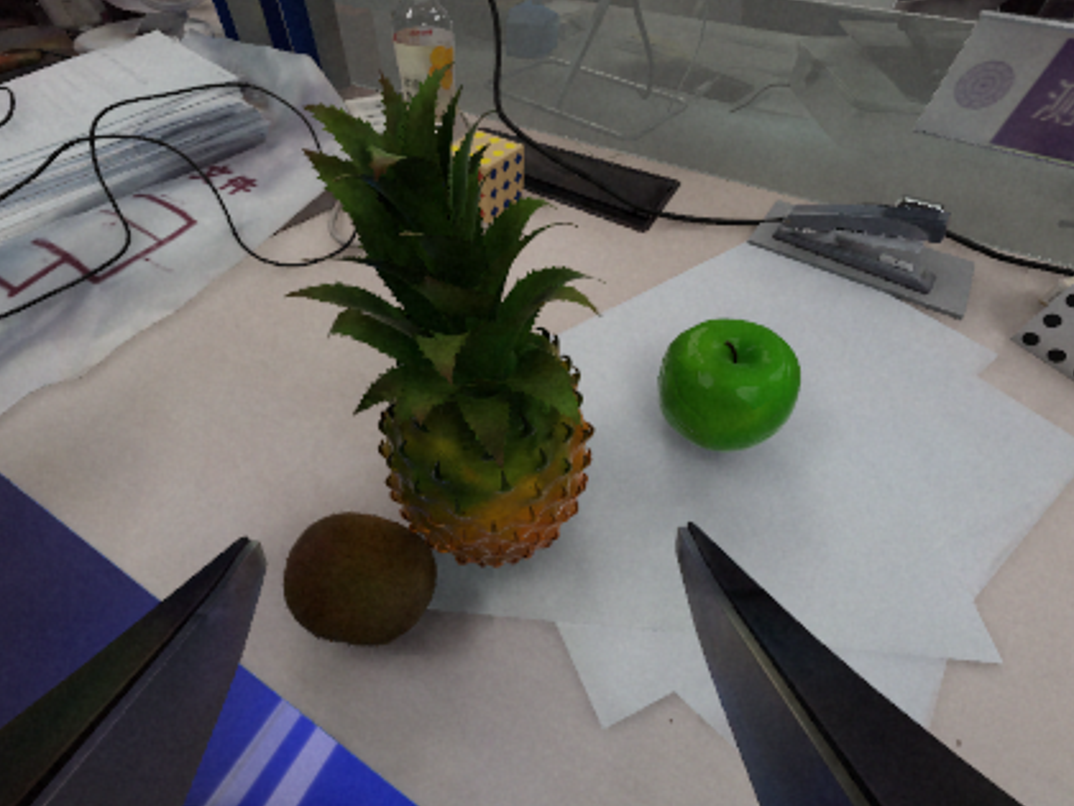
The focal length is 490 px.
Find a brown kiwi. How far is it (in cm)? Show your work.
Location: (326, 584)
Edge pixels: (289, 554), (427, 606)
Size in pixels = sqrt((427 - 289)^2 + (606 - 554)^2) = 147 px
Actual size: about 6.7 cm
Depth = focal length * actual size / size in pixels = 490 * 6.7 / 147 = 22.3 cm
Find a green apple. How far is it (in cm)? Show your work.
Location: (724, 377)
Edge pixels: (712, 450), (744, 320)
Size in pixels = sqrt((744 - 712)^2 + (450 - 320)^2) = 134 px
Actual size: about 7.9 cm
Depth = focal length * actual size / size in pixels = 490 * 7.9 / 134 = 28.9 cm
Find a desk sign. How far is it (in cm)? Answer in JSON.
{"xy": [1019, 85], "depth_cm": 38.2}
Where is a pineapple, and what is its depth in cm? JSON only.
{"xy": [512, 484], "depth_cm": 18.3}
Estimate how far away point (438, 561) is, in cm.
26.7
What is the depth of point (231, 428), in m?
0.32
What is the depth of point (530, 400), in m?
0.18
